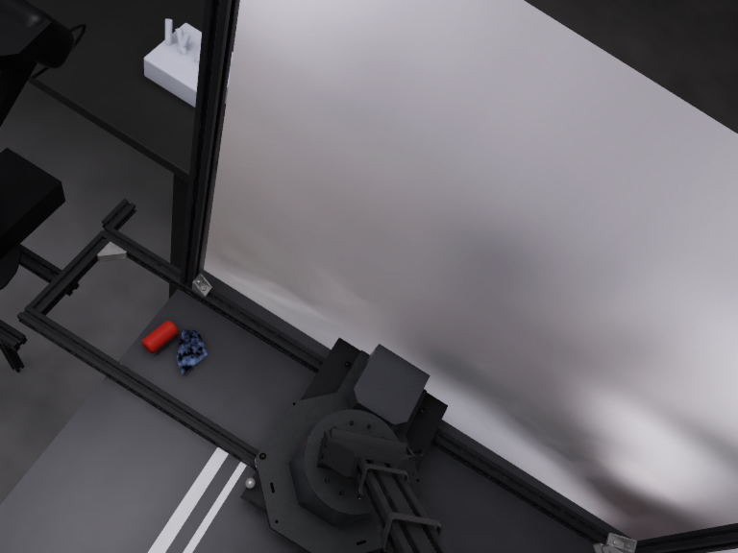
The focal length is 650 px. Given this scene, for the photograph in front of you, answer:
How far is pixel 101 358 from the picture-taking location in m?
0.85

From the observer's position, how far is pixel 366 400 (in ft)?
2.75

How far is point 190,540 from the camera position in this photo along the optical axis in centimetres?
79.7

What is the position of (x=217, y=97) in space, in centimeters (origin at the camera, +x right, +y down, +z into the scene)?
(-13.8, -16.3, 58.8)

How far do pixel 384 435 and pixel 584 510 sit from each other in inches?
14.87

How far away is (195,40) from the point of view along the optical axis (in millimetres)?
1138

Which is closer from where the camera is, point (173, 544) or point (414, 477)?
point (173, 544)

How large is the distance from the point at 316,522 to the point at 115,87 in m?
0.79

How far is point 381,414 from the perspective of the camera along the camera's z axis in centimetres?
83.6

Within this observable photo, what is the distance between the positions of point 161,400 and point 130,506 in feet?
0.44

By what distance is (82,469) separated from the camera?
2.620ft

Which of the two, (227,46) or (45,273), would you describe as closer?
(227,46)

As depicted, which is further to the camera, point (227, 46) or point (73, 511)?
point (73, 511)

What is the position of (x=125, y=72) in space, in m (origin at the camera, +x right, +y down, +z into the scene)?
(-0.422, -0.354, 1.121)

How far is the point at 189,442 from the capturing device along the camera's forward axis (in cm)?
84.9

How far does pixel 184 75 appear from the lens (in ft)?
3.60

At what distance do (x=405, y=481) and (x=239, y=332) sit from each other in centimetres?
40.0

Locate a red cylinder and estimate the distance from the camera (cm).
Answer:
(154, 341), 87.2 cm
